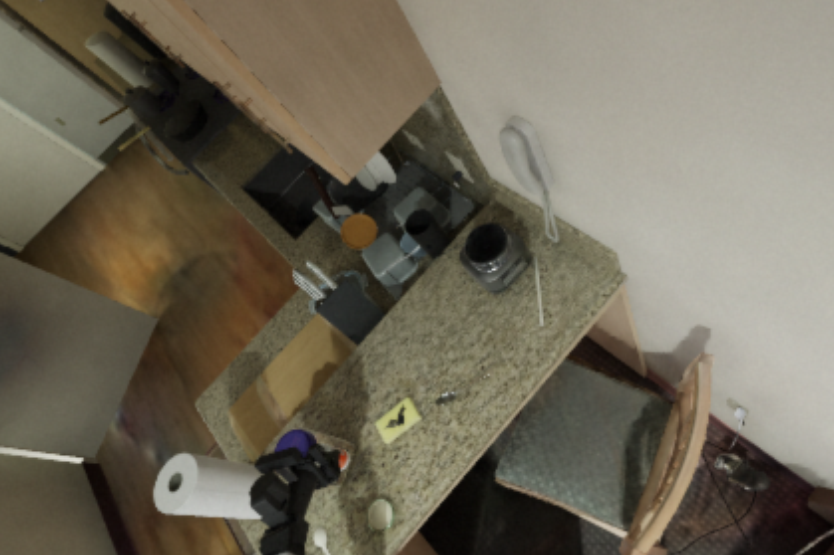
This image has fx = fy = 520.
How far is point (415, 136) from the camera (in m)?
1.654
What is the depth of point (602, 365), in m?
2.262
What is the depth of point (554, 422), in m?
1.579
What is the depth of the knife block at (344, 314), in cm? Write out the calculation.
Physical size ≈ 13.3 cm
Endpoints: (335, 326), (363, 292)
Apparent size = √((363 − 335)² + (326 − 292)²) = 44 px
Depth = focal length × physical size ÷ apparent size = 520 × 13.3 ÷ 44 = 157.2 cm
